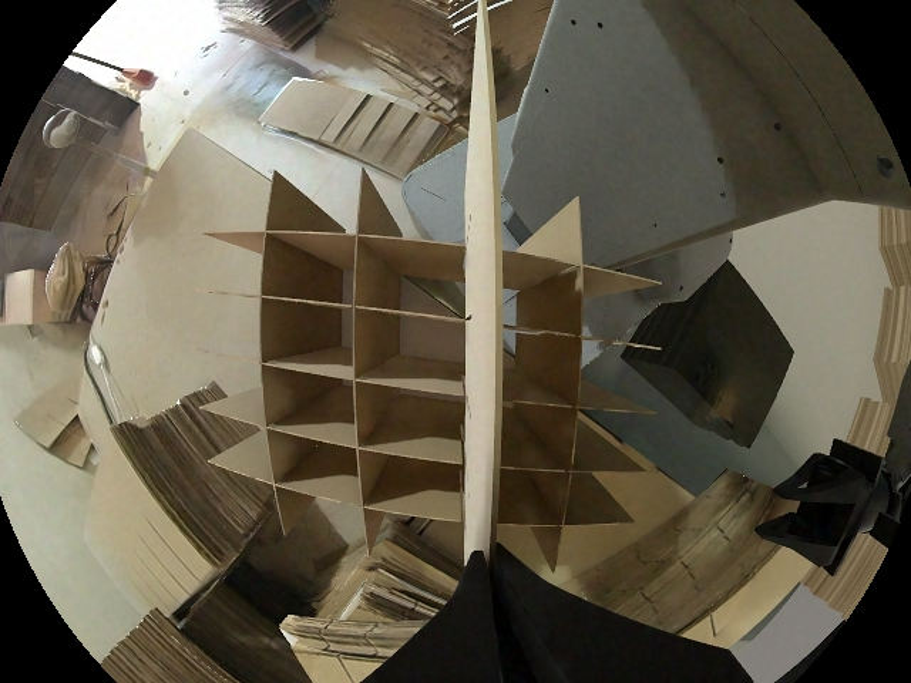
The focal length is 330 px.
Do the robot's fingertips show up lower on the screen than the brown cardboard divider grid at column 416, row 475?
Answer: yes
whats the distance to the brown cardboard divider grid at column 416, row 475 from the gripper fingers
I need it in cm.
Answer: 23.7 cm
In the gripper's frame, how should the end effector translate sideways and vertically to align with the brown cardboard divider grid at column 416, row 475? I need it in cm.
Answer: left by 4.7 cm, then down by 7.7 cm
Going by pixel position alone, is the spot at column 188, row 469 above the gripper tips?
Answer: yes
